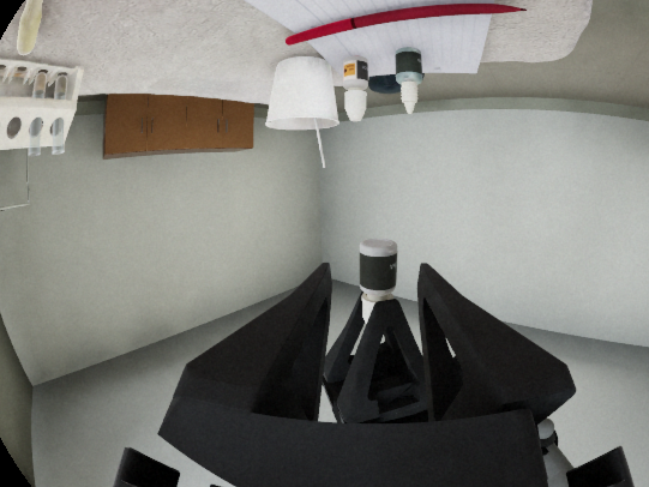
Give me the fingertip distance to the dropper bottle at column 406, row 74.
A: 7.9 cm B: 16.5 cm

B: 16.5 cm

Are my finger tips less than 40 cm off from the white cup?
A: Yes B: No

A: Yes

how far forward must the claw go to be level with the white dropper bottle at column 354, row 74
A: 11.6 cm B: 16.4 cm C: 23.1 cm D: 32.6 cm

B: 16.4 cm

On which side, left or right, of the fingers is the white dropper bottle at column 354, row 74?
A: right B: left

B: left

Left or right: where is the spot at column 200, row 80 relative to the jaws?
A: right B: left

B: left

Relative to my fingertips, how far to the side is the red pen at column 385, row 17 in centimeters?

right by 0.6 cm

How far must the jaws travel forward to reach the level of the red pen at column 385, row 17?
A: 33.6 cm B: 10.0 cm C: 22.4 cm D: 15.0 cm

B: 10.0 cm

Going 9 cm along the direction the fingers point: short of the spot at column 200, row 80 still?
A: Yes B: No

A: Yes

